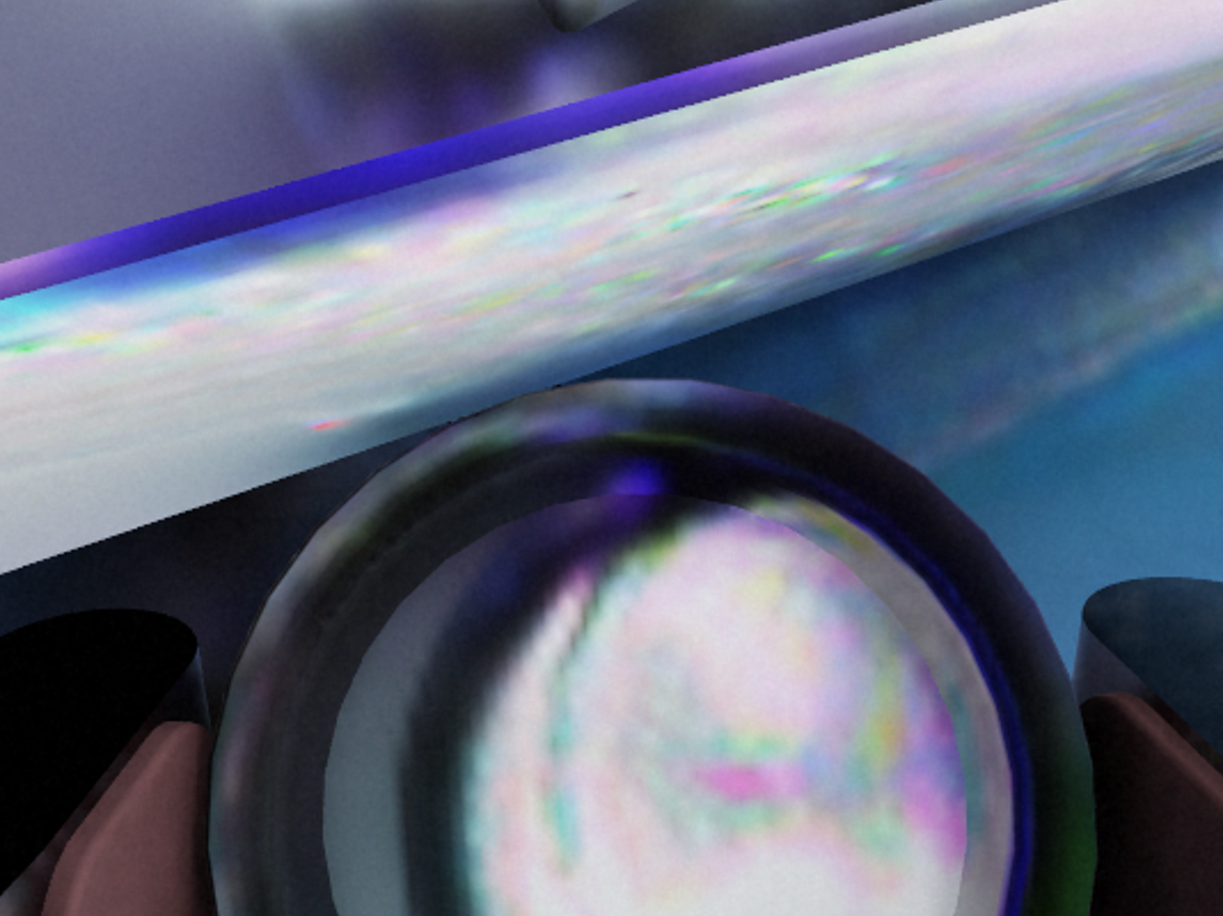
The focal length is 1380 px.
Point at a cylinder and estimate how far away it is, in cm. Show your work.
Pixel: (770, 887)
Edges: (204, 828), (1097, 828)
Apparent span = 1097 - 204 = 893 px
Physical span ≈ 7.5 cm
Distance from the camera = focal length · physical span / apparent span = 1380 · 7.5 / 893 = 11.6 cm
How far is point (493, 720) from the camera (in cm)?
12.8
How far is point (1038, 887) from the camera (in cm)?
11.5
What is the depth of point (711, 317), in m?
0.172
